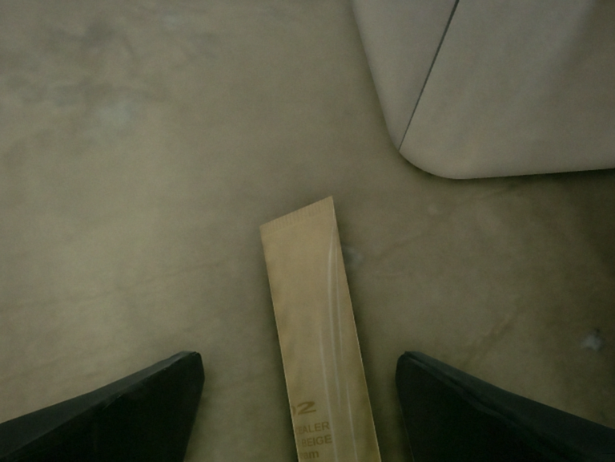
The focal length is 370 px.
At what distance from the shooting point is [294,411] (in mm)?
97

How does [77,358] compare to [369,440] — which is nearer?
[369,440]

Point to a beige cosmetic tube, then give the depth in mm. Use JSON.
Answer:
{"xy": [311, 387], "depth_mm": 96}

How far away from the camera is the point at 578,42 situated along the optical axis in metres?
0.088

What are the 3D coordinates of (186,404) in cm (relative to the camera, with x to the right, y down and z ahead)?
(-2.9, 4.1, 8.8)

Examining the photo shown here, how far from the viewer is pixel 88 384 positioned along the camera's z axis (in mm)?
109

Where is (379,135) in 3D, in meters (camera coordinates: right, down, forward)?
(0.030, -0.039, 0.151)

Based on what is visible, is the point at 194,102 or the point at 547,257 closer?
the point at 547,257

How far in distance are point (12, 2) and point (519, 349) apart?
10.50 inches

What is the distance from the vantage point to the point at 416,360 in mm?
90

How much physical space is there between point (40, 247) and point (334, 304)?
0.337ft

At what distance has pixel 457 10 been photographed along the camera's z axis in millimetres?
93

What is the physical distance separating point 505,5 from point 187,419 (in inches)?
4.78

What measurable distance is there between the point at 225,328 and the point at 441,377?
0.224 ft

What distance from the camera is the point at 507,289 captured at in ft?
0.408

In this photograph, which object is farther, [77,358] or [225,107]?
[225,107]

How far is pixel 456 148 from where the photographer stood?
4.97 inches

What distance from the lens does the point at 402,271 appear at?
0.126 metres
